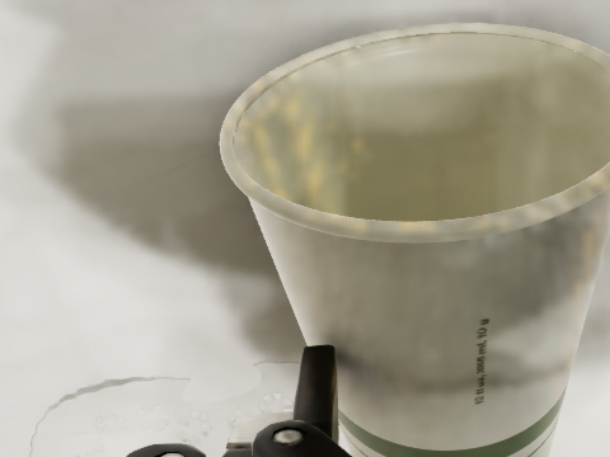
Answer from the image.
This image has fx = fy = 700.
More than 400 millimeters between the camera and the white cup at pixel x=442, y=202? No.
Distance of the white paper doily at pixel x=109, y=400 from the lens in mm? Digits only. 260
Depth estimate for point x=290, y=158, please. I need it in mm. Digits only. 184
